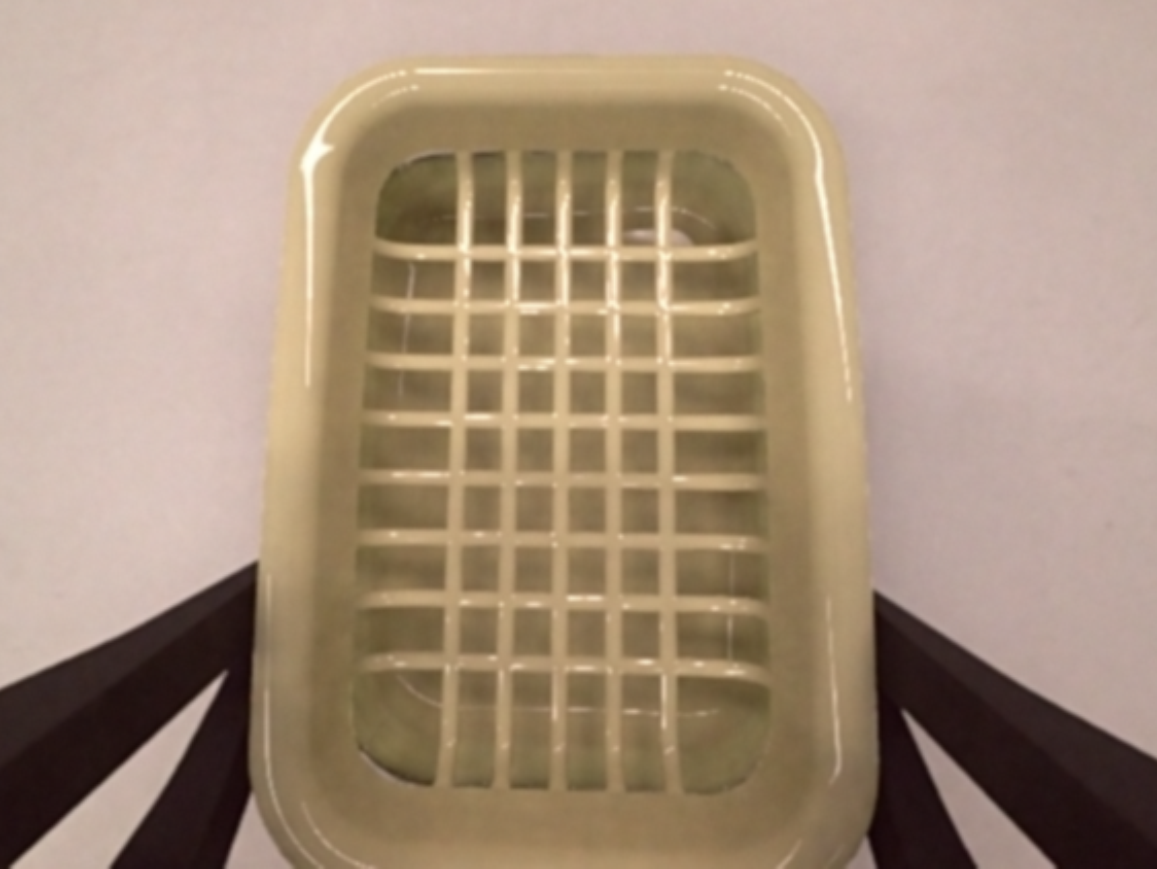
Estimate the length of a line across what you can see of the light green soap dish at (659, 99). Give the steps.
True size: about 8.5 cm
Edge pixels: (265, 461), (866, 461)
Apparent size = 866 - 265 = 601 px
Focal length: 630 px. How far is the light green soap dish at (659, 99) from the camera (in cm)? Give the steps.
Distance = focal length * true size / apparent size = 630 * 8.5 / 601 = 8.9 cm
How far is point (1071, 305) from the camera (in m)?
0.134
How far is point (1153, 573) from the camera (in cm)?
12.7
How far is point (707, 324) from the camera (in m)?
0.139
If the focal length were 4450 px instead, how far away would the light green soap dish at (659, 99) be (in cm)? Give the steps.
Distance = focal length * true size / apparent size = 4450 * 8.5 / 601 = 62.9 cm
